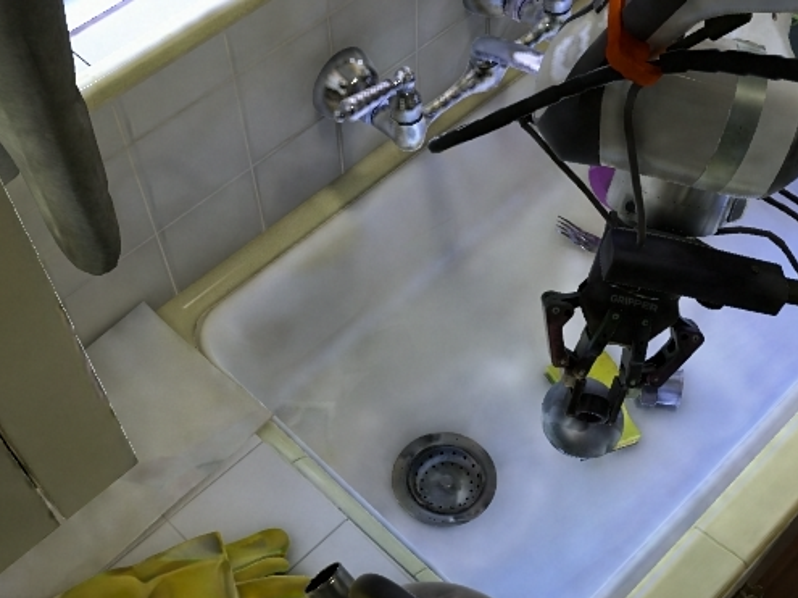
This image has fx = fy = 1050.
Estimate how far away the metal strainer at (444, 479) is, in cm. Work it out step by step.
Real size: about 7.8 cm
Edges: (409, 479), (481, 479)
Size in the image = 481 - 409 = 72 px
Distance from the camera = focal length * real size / size in the image = 1050 * 7.8 / 72 = 113.8 cm
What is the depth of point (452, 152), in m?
1.185
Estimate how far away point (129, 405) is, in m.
0.960
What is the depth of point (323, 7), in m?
0.926
